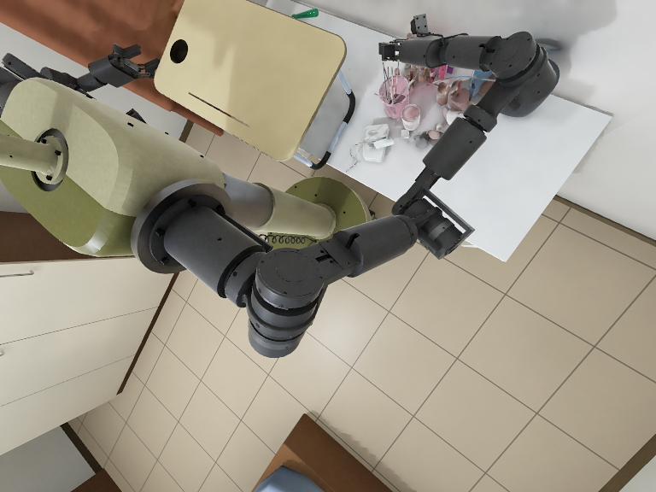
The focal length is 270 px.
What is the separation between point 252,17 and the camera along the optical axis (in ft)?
2.464

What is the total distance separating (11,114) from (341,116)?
794 mm

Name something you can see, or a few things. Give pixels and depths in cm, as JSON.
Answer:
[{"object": "white electronic box", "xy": [372, 131], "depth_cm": 87.6}, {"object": "folding lap table", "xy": [261, 79], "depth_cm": 74.3}]

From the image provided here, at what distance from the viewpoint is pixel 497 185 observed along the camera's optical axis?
31.12 inches

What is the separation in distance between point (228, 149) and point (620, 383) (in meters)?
2.695

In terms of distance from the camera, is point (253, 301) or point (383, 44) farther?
point (383, 44)

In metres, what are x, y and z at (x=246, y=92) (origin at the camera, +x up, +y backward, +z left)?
(0.434, -0.760, 0.231)

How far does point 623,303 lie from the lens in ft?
4.260

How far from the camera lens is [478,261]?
59.02 inches

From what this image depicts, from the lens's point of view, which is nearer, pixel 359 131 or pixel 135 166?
pixel 135 166

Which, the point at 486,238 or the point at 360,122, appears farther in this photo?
the point at 360,122

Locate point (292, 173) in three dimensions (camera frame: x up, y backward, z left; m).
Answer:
(0.503, -1.870, 0.247)

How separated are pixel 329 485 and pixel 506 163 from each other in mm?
1791

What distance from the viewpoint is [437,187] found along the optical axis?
2.768ft

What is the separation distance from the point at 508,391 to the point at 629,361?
0.552 m

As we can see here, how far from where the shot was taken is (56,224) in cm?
38.3

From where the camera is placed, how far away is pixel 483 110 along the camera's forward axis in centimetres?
43.7

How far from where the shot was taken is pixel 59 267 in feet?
4.609
